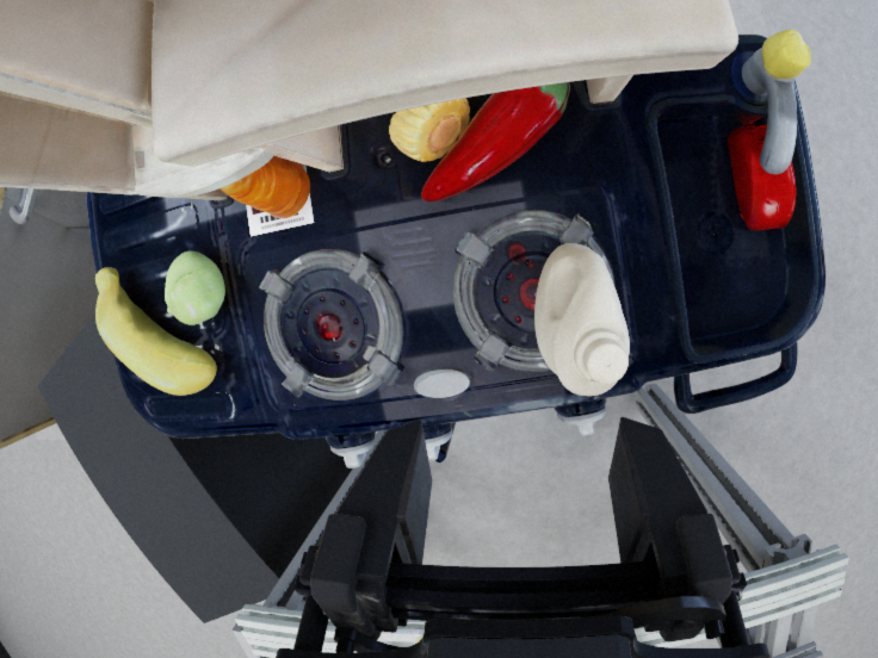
up or down in the picture so the gripper points at the red chili pepper at (514, 128)
=> up
What's the approach-axis offset to the white bottle at (579, 335) from the fingertips? Use cm.
=> 4.0
Estimate the straight-line distance from the gripper tips to the yellow banana at (187, 370). Use cm.
=> 20.4
